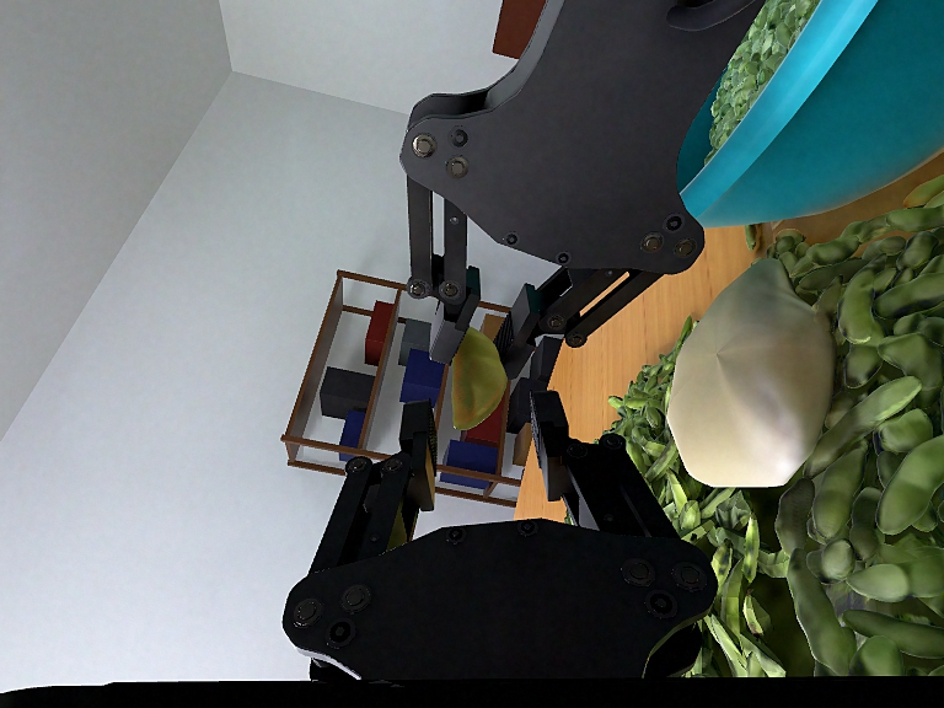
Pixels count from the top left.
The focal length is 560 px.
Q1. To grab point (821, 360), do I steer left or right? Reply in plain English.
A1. To center on point (821, 360), the arm must translate right.

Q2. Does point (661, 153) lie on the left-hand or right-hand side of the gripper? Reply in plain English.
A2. Relative to the gripper, point (661, 153) is on the right.

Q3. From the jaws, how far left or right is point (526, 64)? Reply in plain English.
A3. The arm's lateral step to align the jaws with point (526, 64) is 11 mm right.

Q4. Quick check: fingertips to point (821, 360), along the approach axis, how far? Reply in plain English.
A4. The forward distance from the fingertips along the gripper's axis to point (821, 360) is 56 mm.

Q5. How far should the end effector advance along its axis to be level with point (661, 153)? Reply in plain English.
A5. Along the tool axis, point (661, 153) sits beyond the tool tip by 8 mm.

